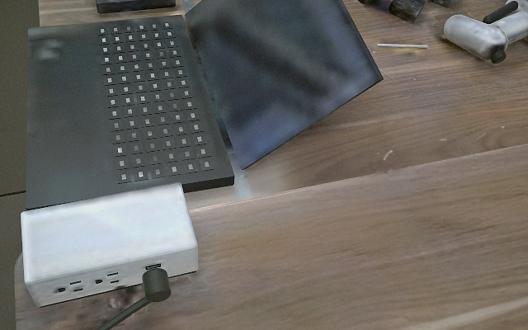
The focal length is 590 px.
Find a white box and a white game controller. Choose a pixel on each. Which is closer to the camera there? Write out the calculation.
White box: pixel (139, 238), depth ≈ 49.7 cm
White game controller: pixel (494, 44), depth ≈ 82.2 cm
Depths: 49.7 < 82.2
Answer: white box
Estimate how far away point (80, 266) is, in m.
0.477
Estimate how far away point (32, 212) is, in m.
0.506
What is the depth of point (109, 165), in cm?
66.5
